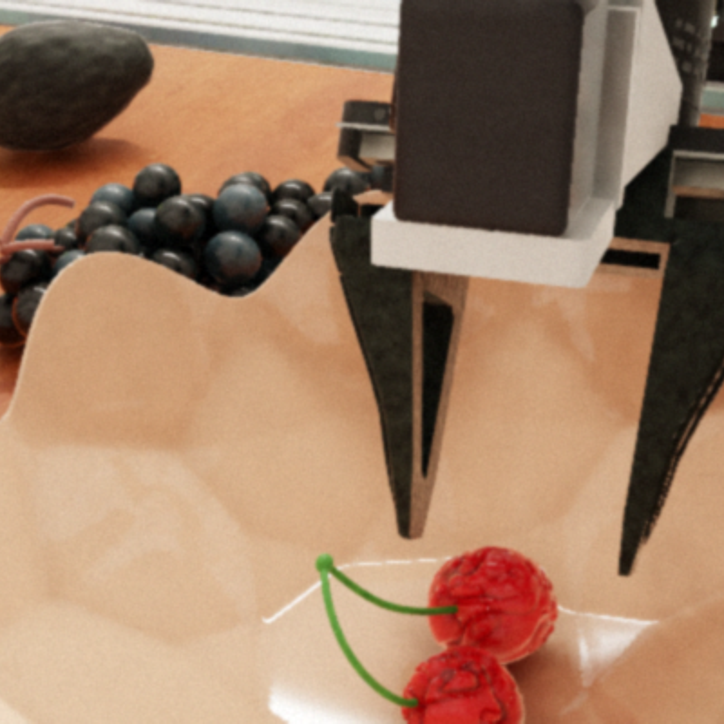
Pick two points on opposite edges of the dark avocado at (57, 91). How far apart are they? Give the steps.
Real size ≈ 6.0 cm
Endpoints: (57, 20), (57, 150)
Apparent size = 150 - 20 = 130 px
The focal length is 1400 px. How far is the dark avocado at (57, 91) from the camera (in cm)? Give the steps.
Distance = focal length * real size / apparent size = 1400 * 6.0 / 130 = 64.6 cm
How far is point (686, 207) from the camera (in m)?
0.347
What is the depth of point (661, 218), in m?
0.298
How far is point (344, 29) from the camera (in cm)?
82.4
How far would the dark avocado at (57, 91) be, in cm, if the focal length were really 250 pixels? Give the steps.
Distance = focal length * real size / apparent size = 250 * 6.0 / 130 = 11.5 cm
